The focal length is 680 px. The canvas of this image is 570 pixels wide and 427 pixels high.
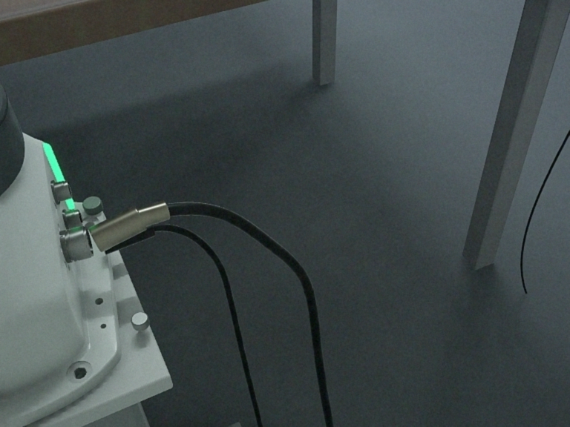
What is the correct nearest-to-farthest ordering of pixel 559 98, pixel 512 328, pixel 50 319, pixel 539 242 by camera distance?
pixel 50 319, pixel 512 328, pixel 539 242, pixel 559 98

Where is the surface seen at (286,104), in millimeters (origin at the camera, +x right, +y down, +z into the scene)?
(3, -270, 1684)

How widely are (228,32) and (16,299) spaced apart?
5.281ft

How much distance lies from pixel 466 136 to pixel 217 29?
79.2 cm

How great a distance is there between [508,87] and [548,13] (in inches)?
5.67

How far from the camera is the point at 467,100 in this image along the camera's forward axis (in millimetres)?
1676

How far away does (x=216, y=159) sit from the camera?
5.088ft

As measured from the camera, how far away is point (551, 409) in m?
1.104

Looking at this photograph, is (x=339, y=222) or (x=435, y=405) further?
(x=339, y=222)

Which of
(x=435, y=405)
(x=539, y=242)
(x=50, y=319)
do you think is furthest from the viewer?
(x=539, y=242)

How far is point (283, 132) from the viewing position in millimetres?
1610

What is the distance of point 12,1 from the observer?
1.886ft

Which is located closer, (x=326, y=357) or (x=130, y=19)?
(x=130, y=19)

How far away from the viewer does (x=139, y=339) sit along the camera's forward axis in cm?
47.2

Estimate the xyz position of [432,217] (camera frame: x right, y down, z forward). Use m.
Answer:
(0.305, 0.008, 1.406)

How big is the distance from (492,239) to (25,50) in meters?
0.928

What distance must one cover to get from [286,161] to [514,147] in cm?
58.1

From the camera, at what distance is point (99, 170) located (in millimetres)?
1536

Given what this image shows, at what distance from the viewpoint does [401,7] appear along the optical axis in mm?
1993

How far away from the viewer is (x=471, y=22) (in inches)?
75.73

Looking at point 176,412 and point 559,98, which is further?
point 559,98

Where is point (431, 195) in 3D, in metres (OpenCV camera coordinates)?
(0.313, -0.039, 1.451)

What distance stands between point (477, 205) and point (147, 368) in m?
0.890
